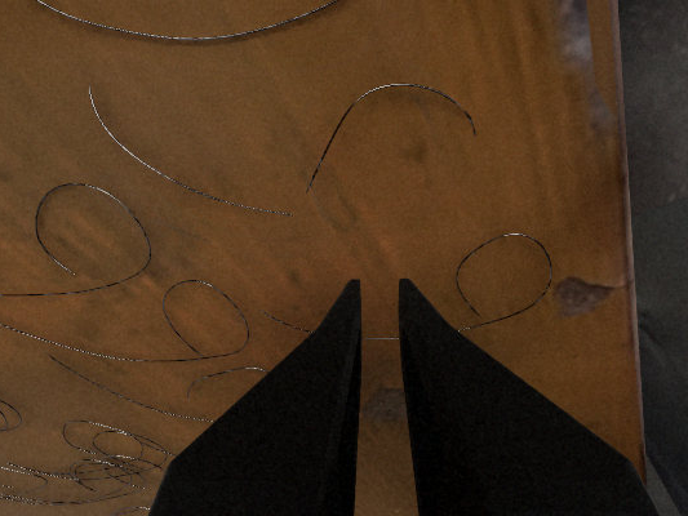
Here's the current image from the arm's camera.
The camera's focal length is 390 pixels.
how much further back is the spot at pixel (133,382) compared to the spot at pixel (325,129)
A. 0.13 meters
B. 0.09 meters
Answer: B
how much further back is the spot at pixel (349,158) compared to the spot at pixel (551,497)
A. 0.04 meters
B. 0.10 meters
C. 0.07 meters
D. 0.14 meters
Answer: B
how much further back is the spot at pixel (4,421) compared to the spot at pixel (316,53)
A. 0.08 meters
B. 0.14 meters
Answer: B
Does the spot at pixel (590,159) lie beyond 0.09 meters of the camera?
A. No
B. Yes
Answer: B
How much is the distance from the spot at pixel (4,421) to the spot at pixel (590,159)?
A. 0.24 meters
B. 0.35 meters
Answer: B
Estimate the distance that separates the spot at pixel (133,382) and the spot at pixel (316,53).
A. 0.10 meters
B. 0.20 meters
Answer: B
